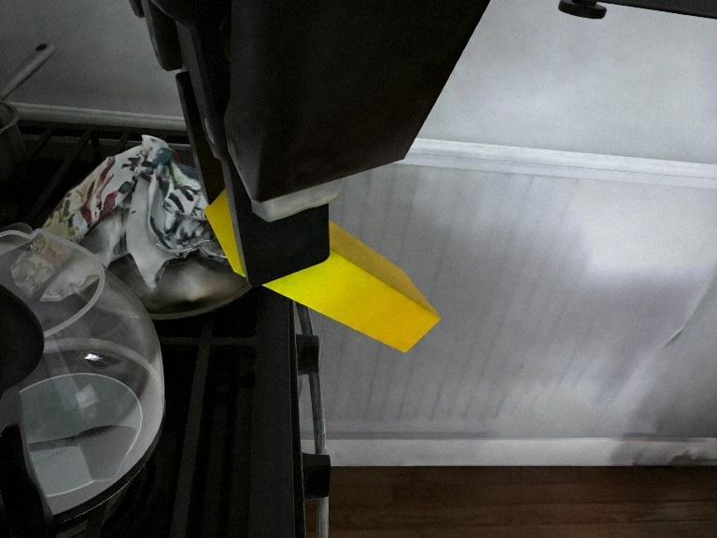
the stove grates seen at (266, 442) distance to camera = 0.4 m
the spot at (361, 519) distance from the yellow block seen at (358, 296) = 1.4 m
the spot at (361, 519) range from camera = 1.4 m
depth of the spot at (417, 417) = 1.4 m
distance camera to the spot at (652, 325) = 1.3 m
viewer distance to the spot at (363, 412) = 1.4 m
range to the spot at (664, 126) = 1.0 m
